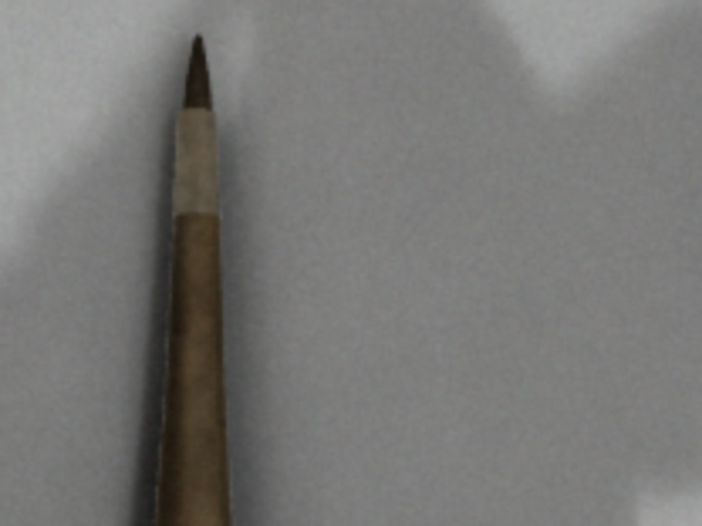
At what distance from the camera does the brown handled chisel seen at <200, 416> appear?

approx. 15.1 cm

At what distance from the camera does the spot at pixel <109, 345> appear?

approx. 16.2 cm

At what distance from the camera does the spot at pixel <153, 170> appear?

approx. 16.8 cm

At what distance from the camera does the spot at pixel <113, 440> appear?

approx. 16.0 cm

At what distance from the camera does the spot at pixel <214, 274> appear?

approx. 15.8 cm

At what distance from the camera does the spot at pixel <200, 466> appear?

approx. 14.9 cm

